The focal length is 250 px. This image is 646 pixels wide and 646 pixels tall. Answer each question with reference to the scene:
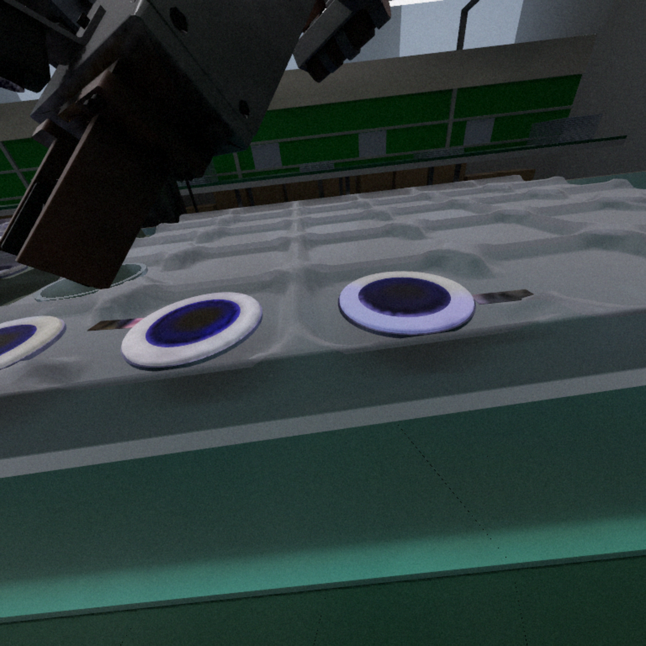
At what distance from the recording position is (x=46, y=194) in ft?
0.409

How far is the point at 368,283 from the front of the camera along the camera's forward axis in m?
0.093

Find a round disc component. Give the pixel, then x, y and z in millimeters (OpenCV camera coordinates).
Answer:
[420, 306], at (29, -5, 76)

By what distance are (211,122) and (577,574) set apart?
147 millimetres

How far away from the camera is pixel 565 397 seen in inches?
2.45

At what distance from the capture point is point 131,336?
77 millimetres

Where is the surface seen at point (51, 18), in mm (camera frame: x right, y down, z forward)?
(-588, -659, 550)

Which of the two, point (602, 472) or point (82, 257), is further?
point (82, 257)

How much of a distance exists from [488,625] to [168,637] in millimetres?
44

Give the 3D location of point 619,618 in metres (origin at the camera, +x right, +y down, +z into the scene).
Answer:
(0.039, 0.039, 0.034)

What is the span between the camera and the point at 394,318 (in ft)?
0.235

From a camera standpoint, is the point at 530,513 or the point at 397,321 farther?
the point at 397,321

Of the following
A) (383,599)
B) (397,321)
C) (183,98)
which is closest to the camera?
(383,599)

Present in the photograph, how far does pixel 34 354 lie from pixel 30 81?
107mm

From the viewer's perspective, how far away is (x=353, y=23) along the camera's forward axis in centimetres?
38.0

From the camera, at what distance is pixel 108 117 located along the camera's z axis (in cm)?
9.3

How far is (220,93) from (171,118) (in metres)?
0.026

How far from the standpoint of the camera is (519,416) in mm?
59
